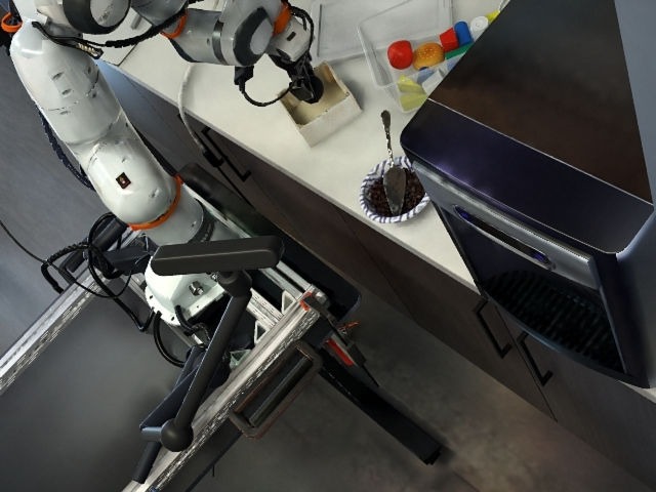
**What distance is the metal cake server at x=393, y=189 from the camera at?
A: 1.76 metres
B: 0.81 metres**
A: 1.76 metres

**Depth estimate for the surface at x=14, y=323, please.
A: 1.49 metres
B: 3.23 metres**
B: 3.23 metres

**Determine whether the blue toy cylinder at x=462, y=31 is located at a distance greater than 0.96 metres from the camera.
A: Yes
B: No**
A: Yes

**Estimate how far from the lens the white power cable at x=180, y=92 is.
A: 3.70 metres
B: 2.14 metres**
B: 2.14 metres

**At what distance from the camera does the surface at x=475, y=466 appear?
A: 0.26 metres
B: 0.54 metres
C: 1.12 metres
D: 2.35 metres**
D: 2.35 metres

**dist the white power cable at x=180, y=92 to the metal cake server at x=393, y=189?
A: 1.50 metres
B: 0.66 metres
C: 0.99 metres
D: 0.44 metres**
B: 0.66 metres

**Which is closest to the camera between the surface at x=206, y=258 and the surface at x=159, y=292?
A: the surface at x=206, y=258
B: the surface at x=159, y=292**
A: the surface at x=206, y=258

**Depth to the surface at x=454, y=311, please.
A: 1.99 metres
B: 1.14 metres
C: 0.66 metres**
A: 1.99 metres

